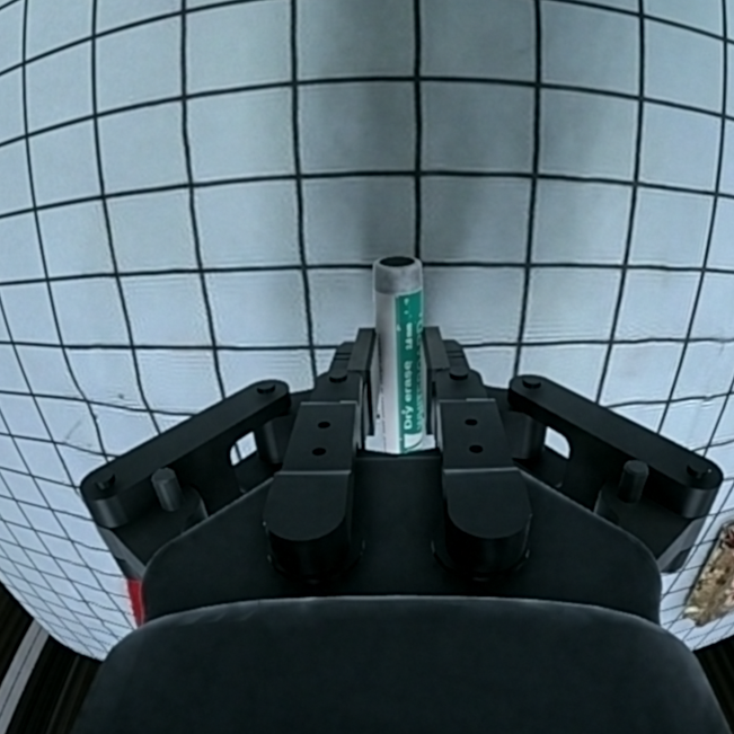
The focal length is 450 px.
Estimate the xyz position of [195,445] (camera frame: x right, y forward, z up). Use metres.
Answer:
(-0.037, 0.091, -0.017)

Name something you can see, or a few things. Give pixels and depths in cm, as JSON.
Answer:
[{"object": "marker", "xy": [394, 288], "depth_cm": 13.5}]

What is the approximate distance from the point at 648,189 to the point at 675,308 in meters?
0.064

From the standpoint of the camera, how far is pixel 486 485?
65 millimetres

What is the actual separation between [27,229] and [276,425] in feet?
0.634

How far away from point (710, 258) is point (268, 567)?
228mm

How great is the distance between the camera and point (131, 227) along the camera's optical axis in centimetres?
18.3

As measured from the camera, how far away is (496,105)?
0.148 metres

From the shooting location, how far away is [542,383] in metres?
0.108

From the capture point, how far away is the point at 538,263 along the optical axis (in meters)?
0.180

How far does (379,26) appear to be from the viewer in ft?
0.448

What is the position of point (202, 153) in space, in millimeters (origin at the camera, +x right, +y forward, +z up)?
(-71, 165, 87)

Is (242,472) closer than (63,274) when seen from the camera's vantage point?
Yes

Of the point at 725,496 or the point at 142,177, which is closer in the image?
the point at 142,177

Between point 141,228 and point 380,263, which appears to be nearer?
point 380,263

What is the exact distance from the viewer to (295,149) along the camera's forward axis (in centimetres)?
16.3

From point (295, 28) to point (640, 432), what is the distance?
178 millimetres

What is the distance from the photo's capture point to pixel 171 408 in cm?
22.9
